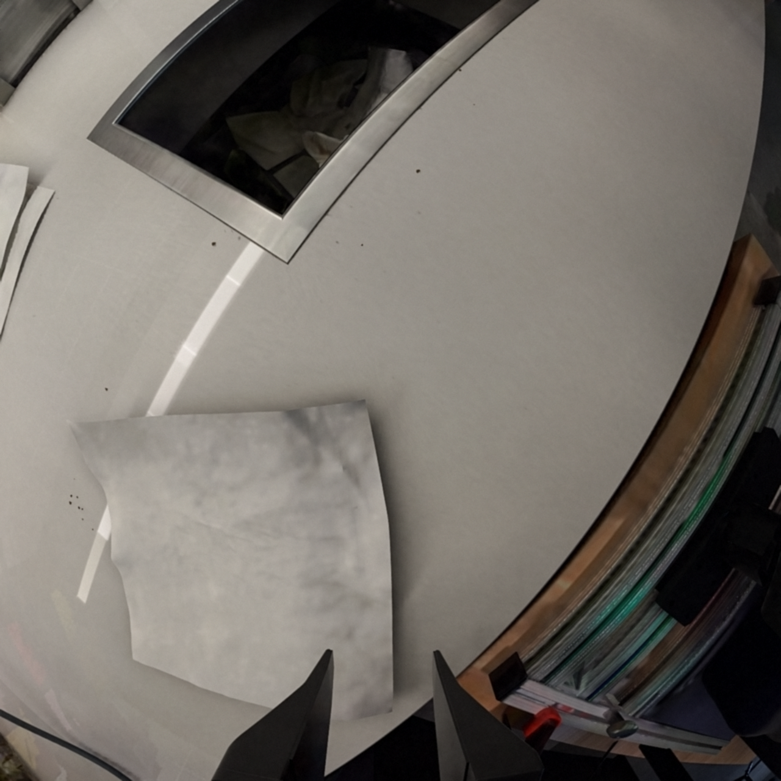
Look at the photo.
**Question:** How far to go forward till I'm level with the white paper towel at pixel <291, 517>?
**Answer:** Looks like 0.9 cm.

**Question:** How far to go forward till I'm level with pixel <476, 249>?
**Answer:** Looks like 1.2 cm.

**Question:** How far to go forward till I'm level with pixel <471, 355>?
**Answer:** Looks like 2.0 cm.

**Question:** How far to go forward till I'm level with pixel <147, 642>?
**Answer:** Looks like 3.1 cm.

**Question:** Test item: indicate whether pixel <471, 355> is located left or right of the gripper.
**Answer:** Right, that's it.

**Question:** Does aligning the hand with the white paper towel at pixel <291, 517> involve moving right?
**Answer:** no

